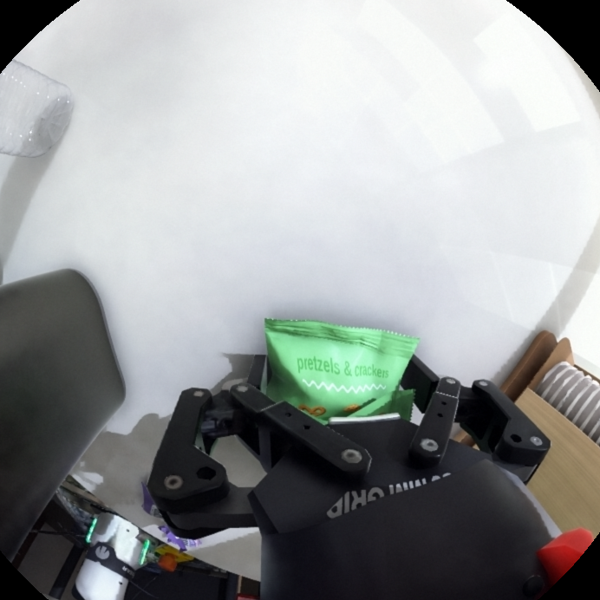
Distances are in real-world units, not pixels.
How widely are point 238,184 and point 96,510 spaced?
751 millimetres

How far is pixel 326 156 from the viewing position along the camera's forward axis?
0.429 ft

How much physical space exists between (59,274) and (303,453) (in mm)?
174

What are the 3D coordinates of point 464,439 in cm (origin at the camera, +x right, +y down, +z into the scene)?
(15.0, 12.3, 17.9)

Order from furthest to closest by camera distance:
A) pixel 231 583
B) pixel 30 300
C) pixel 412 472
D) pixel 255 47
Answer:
1. pixel 231 583
2. pixel 255 47
3. pixel 30 300
4. pixel 412 472

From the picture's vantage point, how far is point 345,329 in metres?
0.129

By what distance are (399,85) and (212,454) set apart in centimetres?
30.0

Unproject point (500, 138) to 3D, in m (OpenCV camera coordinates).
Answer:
(0.151, -0.123, 0.128)

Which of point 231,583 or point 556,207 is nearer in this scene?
point 556,207

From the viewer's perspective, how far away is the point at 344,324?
0.154m

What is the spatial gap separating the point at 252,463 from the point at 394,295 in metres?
0.167

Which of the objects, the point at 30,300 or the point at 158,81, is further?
the point at 158,81

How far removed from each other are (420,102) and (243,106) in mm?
111

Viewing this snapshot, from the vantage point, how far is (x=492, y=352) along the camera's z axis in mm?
168

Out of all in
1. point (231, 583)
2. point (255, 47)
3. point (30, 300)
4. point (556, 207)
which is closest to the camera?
point (30, 300)

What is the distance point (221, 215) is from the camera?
13.5cm

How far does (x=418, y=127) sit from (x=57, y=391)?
10.15 inches

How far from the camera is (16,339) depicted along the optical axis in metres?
0.067

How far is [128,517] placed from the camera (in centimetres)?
20.7

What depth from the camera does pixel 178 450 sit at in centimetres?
6.4

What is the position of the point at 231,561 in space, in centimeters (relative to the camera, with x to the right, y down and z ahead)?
(-10.0, 39.2, 23.9)

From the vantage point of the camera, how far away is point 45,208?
0.396ft

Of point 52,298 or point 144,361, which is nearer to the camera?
point 52,298
